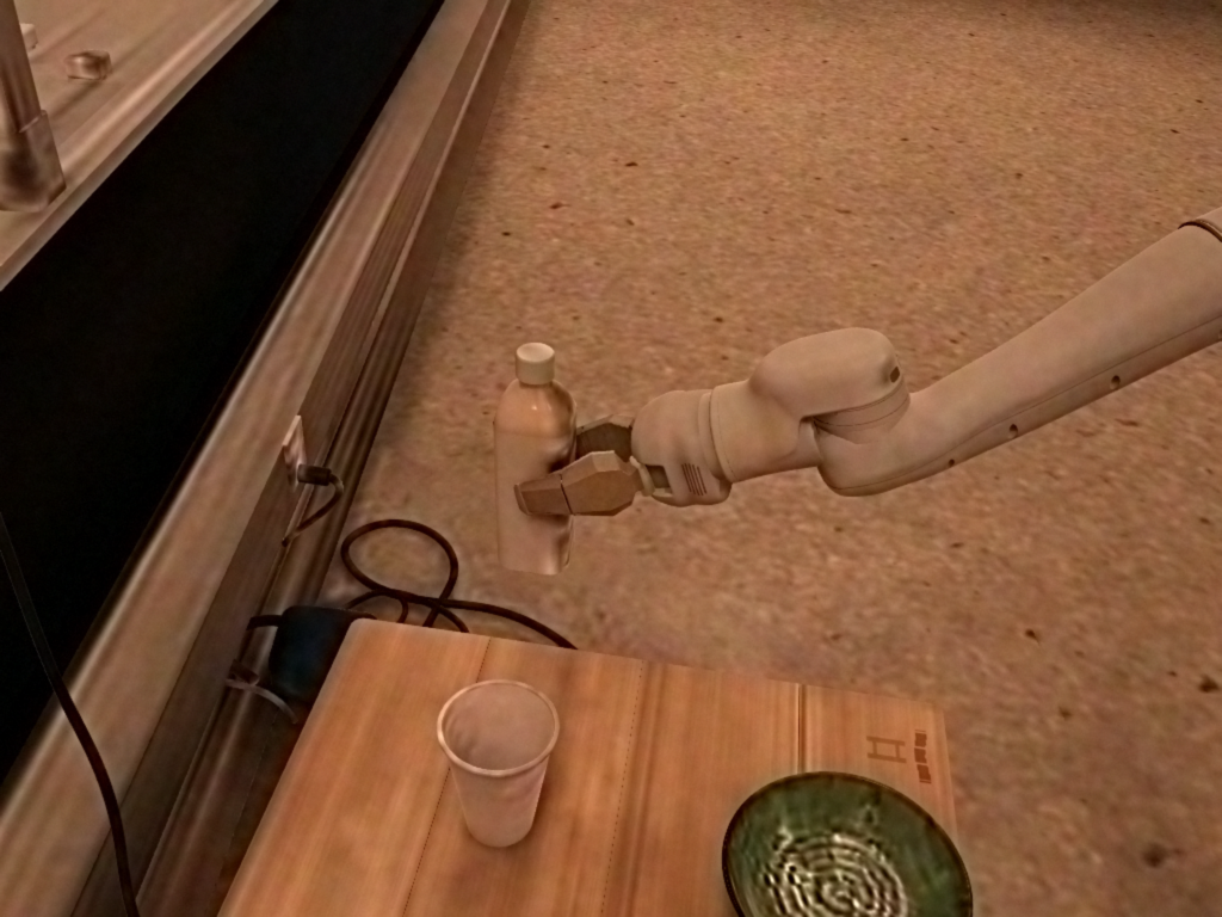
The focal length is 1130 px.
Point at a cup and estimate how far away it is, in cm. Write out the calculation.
Pixel: (512, 733)
Opposite edges: (482, 681), (531, 826)
Size in the image = sqrt((531 - 482)**2 + (826 - 681)**2) = 153 px
Physical size ~ 13.6 cm
Depth = focal length * physical size / size in the image = 1130 * 13.6 / 153 = 100.4 cm
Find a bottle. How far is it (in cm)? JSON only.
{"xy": [548, 546], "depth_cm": 95.0}
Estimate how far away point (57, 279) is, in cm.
111.7
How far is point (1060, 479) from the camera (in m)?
2.196
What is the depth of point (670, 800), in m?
1.016
